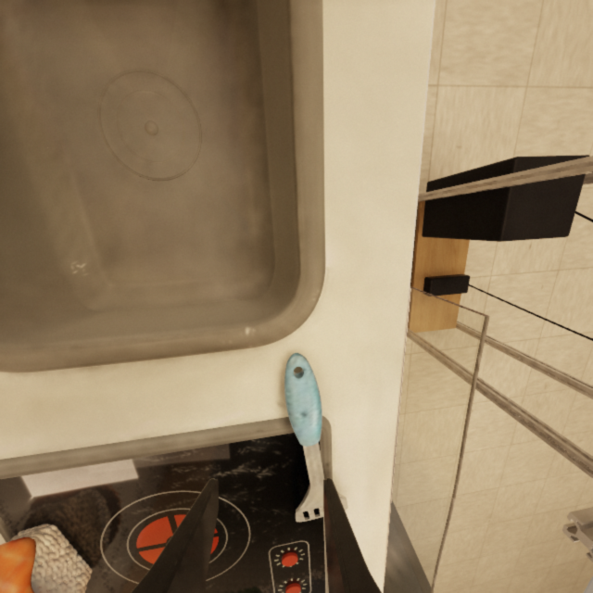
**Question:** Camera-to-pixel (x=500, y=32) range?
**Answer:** 69.0 centimetres

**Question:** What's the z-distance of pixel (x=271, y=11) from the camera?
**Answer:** 10.5 centimetres

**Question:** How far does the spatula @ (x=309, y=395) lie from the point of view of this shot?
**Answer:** 12.5 centimetres

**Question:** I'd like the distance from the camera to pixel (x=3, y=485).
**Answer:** 12.4 centimetres

